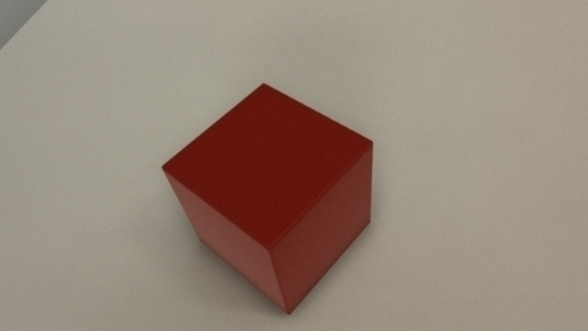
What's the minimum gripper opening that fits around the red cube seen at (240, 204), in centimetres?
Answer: 6.4 cm
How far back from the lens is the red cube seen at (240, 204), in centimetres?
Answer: 13.4 cm
